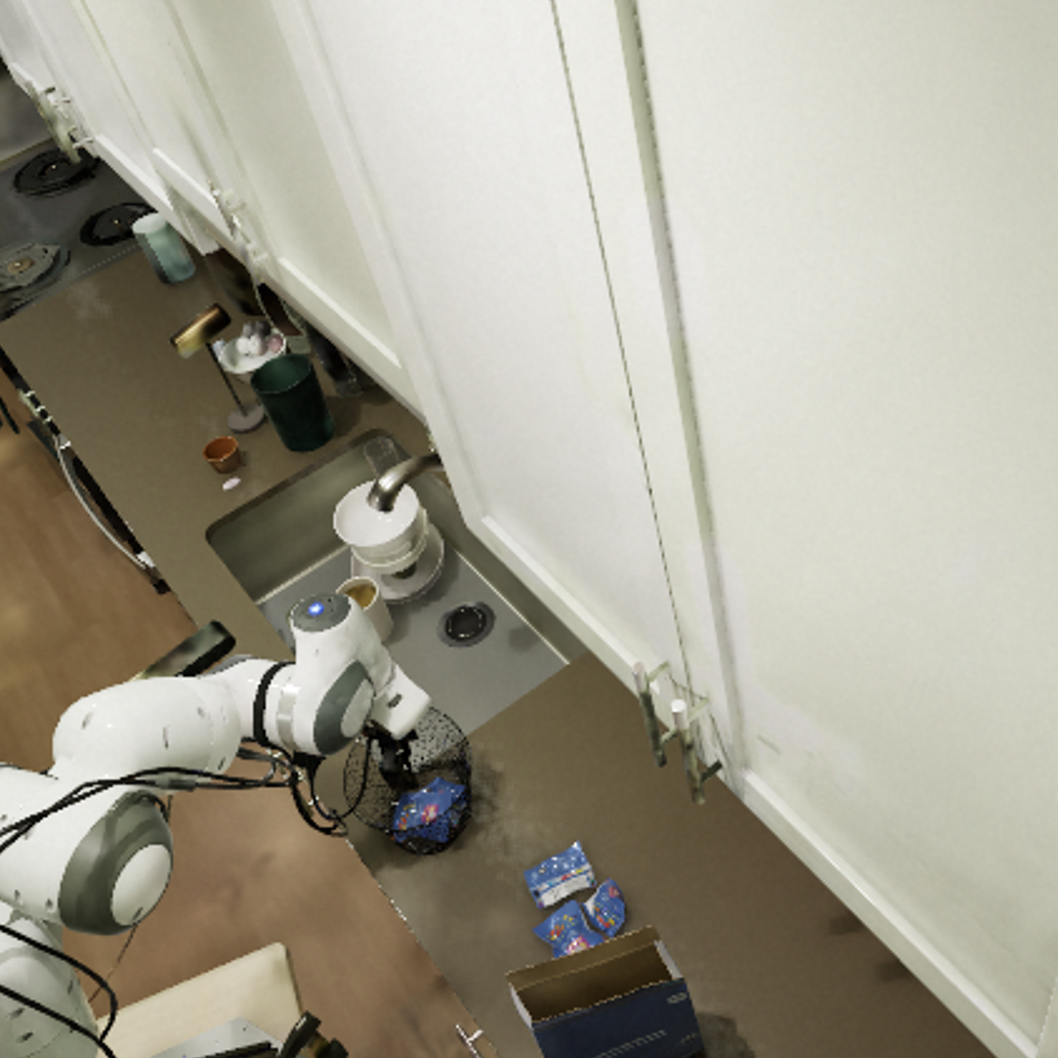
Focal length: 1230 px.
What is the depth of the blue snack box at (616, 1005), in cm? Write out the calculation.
Physical size ≈ 17.0 cm
Endpoints: (539, 1045), (681, 972)
Size in the image = √((681 - 539)² + (1045 - 972)²) = 160 px
Depth = focal length · physical size / size in the image = 1230 · 17.0 / 160 = 130.7 cm
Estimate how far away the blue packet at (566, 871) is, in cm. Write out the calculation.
Physical size ≈ 8.4 cm
Endpoints: (529, 888), (587, 862)
Size in the image = √((587 - 529)² + (888 - 862)²) = 64 px
Depth = focal length · physical size / size in the image = 1230 · 8.4 / 64 = 161.4 cm
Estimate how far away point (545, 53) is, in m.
0.674
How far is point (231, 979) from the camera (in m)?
1.674
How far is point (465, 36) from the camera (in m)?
0.767
